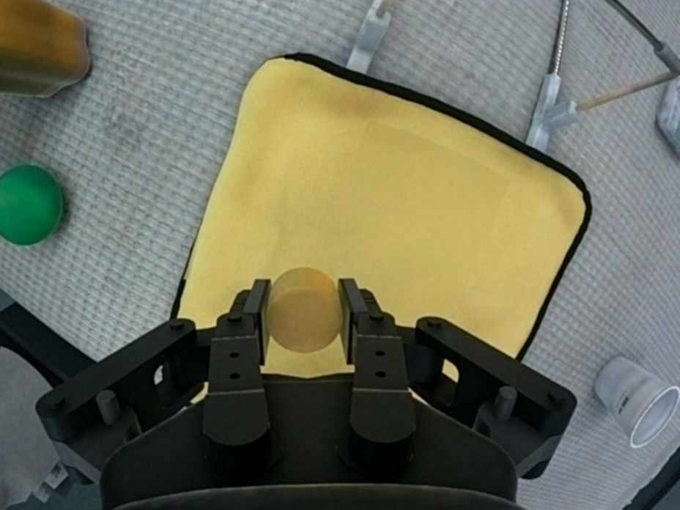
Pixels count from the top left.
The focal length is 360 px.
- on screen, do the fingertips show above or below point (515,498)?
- Above.
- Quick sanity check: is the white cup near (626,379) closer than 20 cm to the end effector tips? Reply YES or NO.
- NO.
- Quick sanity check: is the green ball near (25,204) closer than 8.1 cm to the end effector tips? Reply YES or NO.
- NO.
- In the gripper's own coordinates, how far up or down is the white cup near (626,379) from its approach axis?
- Down: 12.6 cm.
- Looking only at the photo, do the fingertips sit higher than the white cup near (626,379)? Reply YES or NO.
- YES.
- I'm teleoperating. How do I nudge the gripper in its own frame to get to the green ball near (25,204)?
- Left: 19.1 cm, then up: 4.2 cm, then forward: 5.7 cm.
